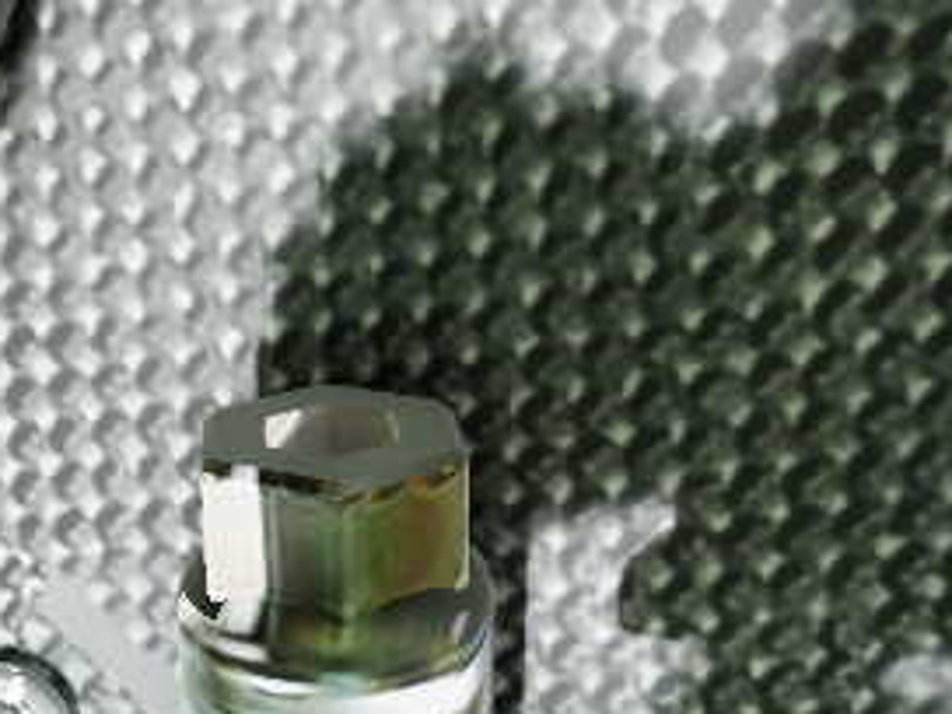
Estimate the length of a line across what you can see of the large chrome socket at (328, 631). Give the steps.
Real span: about 2.9 cm
Edges: (179, 631), (493, 631)
Span in the image = 493 - 179 = 314 px
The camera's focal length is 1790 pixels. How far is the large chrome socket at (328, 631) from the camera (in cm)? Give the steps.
Depth = focal length * real span / span in the image = 1790 * 2.9 / 314 = 16.5 cm
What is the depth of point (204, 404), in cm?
18.4
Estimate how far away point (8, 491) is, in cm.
19.7
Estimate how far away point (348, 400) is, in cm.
16.9
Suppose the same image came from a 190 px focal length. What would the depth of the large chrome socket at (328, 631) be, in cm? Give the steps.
Depth = focal length * real span / span in the image = 190 * 2.9 / 314 = 1.8 cm
